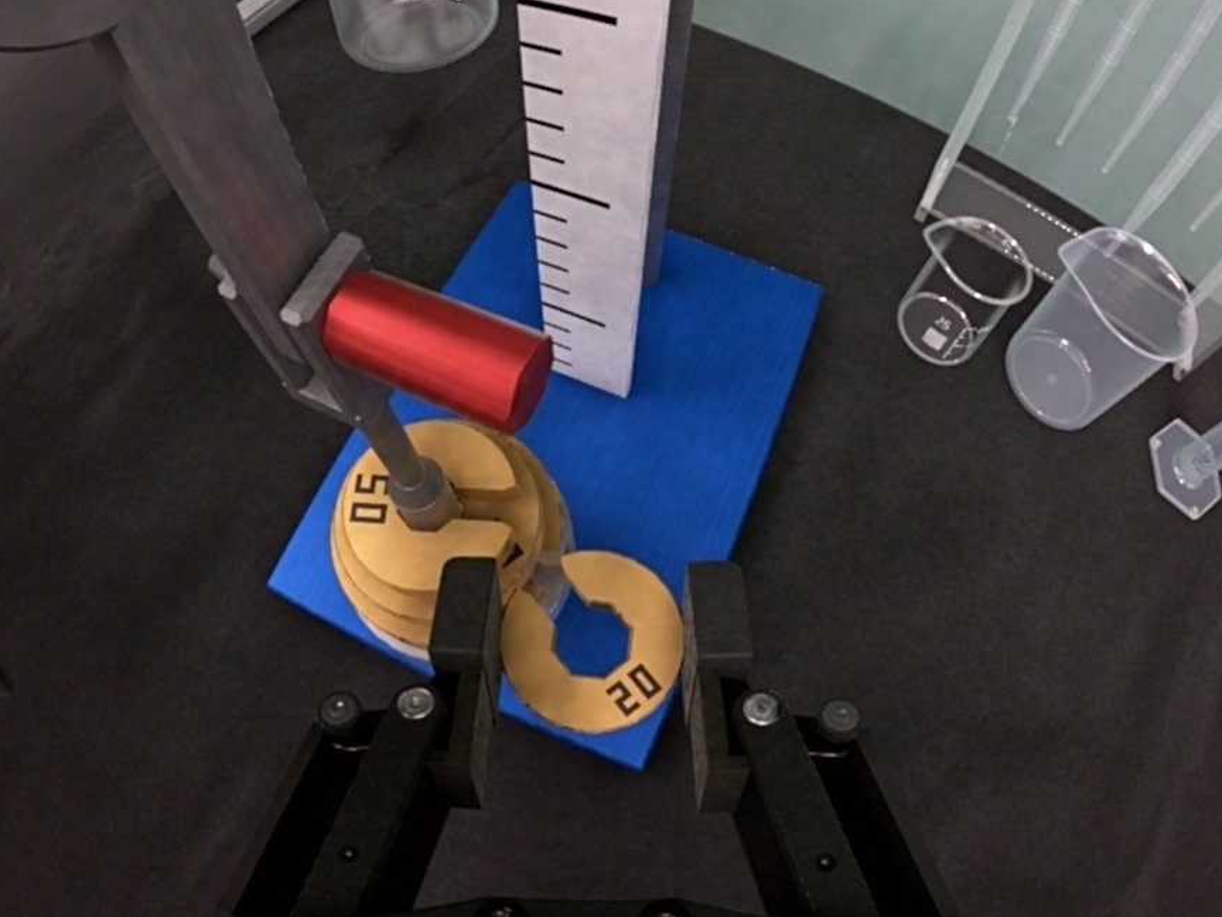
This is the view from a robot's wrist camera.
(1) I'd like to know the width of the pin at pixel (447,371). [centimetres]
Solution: 1.1
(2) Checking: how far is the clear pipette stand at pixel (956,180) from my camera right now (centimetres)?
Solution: 29.3
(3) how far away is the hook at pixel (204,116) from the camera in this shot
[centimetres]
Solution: 4.7
